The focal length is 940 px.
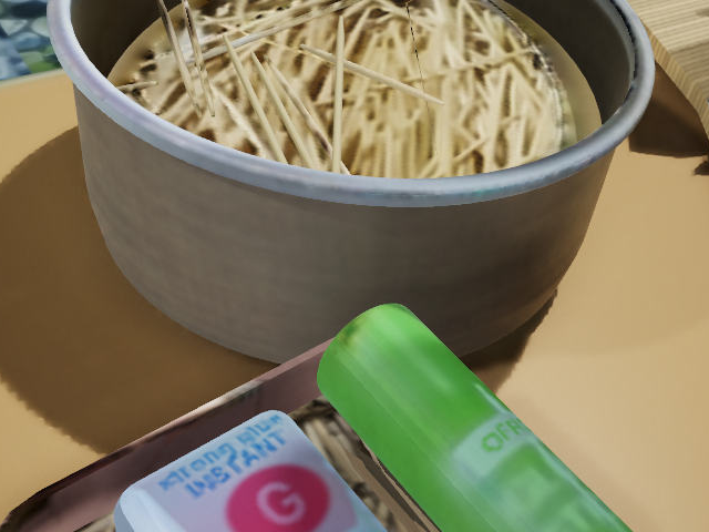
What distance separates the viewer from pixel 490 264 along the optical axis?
16.2 cm

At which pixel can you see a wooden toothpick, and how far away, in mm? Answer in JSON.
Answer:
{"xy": [246, 87], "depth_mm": 198}

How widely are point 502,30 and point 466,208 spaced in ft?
0.27

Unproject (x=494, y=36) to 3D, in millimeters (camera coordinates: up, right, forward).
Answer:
(53, 32, 216)

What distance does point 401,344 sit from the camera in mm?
138

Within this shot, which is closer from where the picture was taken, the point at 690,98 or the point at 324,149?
the point at 324,149

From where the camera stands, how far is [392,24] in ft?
0.71

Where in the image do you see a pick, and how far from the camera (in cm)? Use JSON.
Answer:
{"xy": [345, 2], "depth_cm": 21.9}

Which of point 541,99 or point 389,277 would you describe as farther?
point 541,99

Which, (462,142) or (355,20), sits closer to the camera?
(462,142)

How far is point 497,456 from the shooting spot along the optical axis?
125mm

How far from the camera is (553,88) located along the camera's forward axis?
0.676ft

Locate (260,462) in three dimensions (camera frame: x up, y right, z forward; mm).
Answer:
(-28, -13, 134)

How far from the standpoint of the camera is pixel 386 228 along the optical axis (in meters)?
0.15

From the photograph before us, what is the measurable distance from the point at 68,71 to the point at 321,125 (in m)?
0.06

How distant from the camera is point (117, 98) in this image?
151 mm

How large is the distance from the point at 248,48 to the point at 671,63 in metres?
0.13

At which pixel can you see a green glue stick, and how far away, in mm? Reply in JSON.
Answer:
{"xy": [469, 459], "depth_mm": 126}

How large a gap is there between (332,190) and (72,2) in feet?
0.24

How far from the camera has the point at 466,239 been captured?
0.509ft
